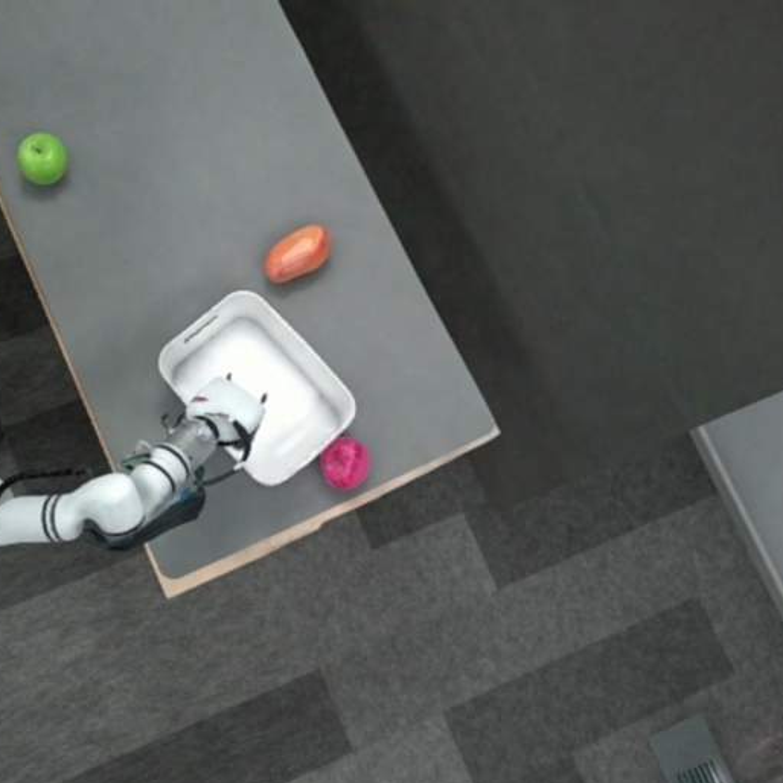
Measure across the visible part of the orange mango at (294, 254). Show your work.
True size ≈ 12.1 cm
Opposite edges: (265, 269), (329, 237)
Apparent size = √((329 - 265)² + (269 - 237)²) = 72 px
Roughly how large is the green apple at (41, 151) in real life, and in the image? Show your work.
True size ≈ 8.2 cm
Opposite edges: (41, 132), (41, 184)
Apparent size = 184 - 132 = 52 px
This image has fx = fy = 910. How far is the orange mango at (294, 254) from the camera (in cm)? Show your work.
Distance = focal length · true size / apparent size = 910 · 12.1 / 72 = 152.9 cm
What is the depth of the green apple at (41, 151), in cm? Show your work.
Distance = focal length · true size / apparent size = 910 · 8.2 / 52 = 143.5 cm
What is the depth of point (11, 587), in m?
2.17
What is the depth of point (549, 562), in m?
2.27
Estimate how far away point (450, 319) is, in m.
2.04
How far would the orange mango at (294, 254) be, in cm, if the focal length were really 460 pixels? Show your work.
Distance = focal length · true size / apparent size = 460 · 12.1 / 72 = 77.3 cm
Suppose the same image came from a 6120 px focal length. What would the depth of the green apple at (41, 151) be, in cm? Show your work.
Distance = focal length · true size / apparent size = 6120 · 8.2 / 52 = 965.1 cm
